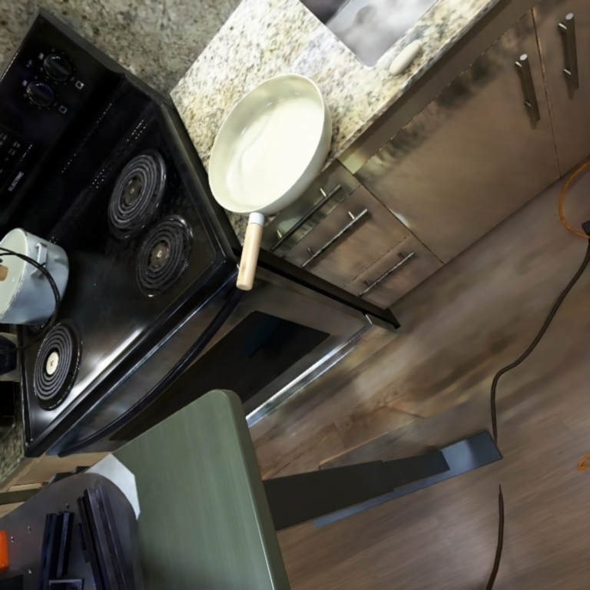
1. Relative to the camera, is the drawer at pixel (376,291) farther off than the pan at pixel (293,114)? Return JSON.
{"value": true}
2. The range knob at pixel (59,67) — depth, in millimetres? Return JSON.
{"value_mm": 894}
3. The cabinet door at pixel (453,163) to the drawer at pixel (376,291), how far, in millimetres? Return JSON.
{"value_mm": 464}
4. depth from camera for the spot at (363,518)
(in millimetres) Return JSON.
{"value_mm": 1408}
